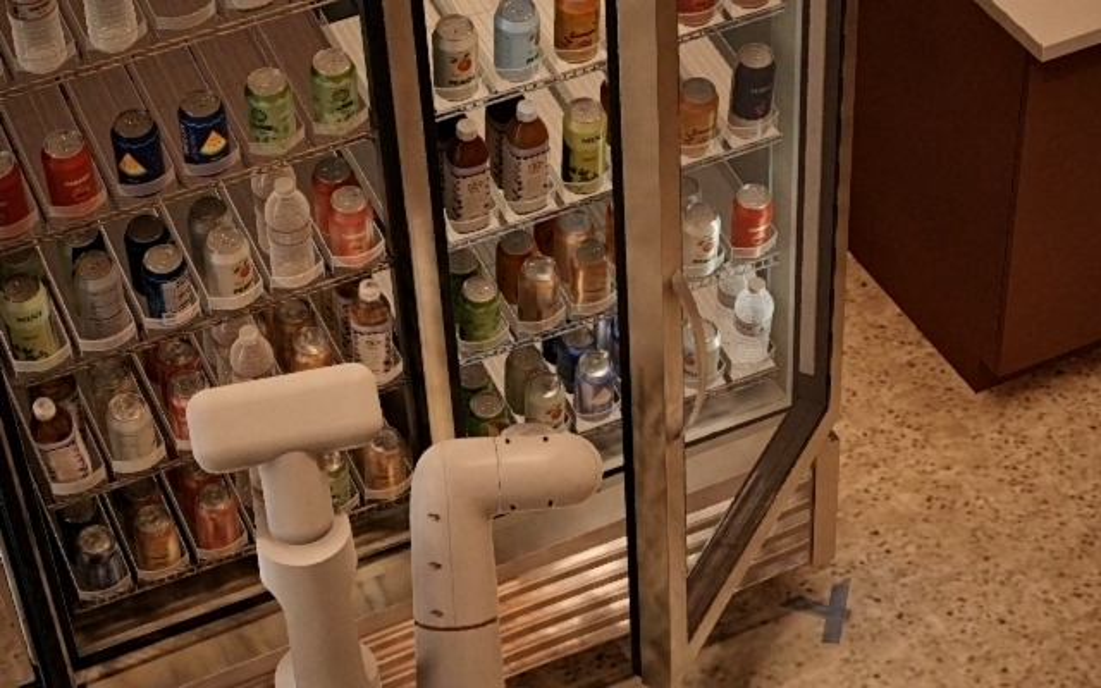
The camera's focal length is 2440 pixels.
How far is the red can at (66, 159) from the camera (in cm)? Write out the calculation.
Physical size ≈ 10.3 cm
Edges: (60, 130), (76, 204)
Apparent size = √((76 − 60)² + (204 − 130)²) = 76 px
Depth = focal length × physical size / apparent size = 2440 × 10.3 / 76 = 330.7 cm
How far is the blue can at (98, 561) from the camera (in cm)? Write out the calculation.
Physical size ≈ 10.5 cm
Edges: (91, 526), (104, 589)
Apparent size = √((104 − 91)² + (589 − 526)²) = 64 px
Depth = focal length × physical size / apparent size = 2440 × 10.5 / 64 = 400.3 cm
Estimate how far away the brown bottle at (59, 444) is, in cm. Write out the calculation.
Physical size ≈ 6.6 cm
Edges: (39, 453), (80, 436)
Apparent size = √((80 − 39)² + (453 − 436)²) = 44 px
Depth = focal length × physical size / apparent size = 2440 × 6.6 / 44 = 366.0 cm
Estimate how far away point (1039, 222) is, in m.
4.526
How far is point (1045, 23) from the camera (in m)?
4.248
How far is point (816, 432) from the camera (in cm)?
405.7
